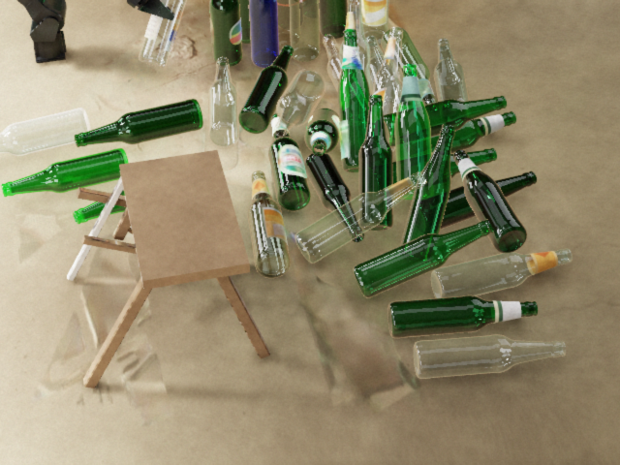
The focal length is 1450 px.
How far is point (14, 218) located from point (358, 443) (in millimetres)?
870

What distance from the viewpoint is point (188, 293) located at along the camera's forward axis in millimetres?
2671

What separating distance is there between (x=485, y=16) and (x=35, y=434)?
58.60 inches

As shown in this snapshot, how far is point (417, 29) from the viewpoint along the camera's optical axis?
328.1 cm

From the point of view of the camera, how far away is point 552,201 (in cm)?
284.1

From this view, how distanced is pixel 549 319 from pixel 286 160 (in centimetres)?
61.1

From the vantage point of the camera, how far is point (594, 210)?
9.251 feet

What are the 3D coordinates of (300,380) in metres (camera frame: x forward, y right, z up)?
(2.509, -0.016, -0.256)

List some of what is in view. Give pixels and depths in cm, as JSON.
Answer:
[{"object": "green bottle", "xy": [482, 191], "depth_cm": 268.7}, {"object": "clear bottle", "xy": [151, 48], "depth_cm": 307.3}, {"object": "wooden stool", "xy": [198, 227], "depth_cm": 242.4}]

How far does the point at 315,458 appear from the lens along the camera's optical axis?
2.382 metres

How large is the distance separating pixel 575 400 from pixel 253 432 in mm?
551

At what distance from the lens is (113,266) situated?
8.942 feet

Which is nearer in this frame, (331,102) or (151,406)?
(151,406)

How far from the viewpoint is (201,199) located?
2.477m

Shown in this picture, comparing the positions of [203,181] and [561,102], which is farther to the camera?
[561,102]

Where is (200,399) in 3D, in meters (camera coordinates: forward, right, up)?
(2.480, -0.188, -0.286)

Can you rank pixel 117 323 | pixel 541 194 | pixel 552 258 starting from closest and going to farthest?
pixel 117 323
pixel 552 258
pixel 541 194

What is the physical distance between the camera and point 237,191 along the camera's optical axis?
2.879 m
